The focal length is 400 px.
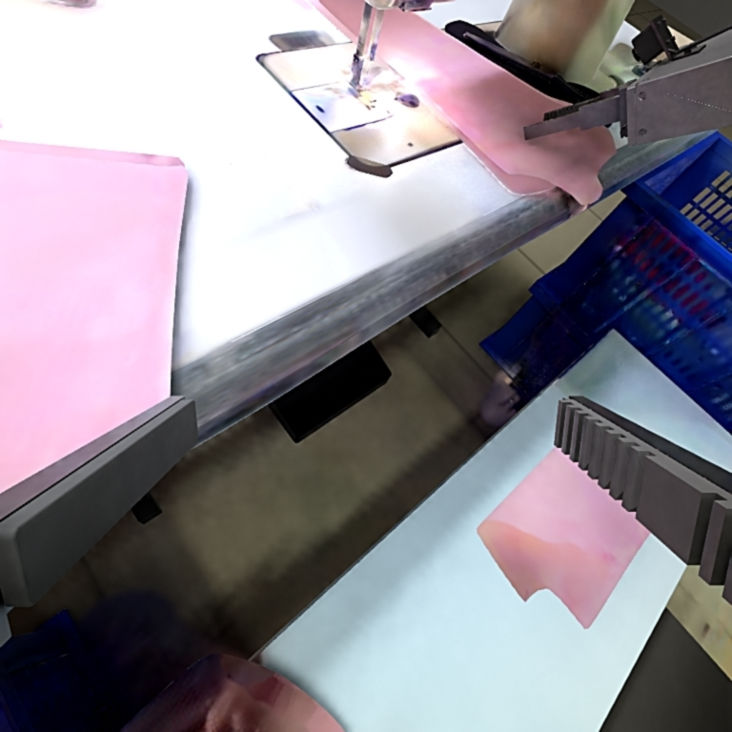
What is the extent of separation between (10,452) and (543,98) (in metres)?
0.59

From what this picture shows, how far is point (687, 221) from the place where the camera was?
2.296 feet

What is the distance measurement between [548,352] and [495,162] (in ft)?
2.52

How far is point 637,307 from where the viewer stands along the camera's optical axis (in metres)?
0.84

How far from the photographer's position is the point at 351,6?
481 millimetres

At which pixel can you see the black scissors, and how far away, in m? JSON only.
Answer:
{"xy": [574, 96], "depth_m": 0.493}

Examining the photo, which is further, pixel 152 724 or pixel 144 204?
pixel 152 724

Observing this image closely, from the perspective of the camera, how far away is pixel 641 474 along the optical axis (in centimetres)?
7.2

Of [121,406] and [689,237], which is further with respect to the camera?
[689,237]

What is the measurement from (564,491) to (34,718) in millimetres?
765

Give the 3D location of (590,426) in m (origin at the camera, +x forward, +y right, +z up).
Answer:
(0.087, 0.048, -0.013)

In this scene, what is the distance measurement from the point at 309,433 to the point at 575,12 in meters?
0.83

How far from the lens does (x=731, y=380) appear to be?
77.1 centimetres

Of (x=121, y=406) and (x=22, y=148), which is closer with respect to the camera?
(x=121, y=406)

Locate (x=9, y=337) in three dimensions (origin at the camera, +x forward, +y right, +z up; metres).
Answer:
(0.206, -0.182, 0.014)

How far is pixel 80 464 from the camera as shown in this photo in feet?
0.22

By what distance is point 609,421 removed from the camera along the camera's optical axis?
3.37 inches

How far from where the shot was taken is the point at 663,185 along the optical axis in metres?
0.95
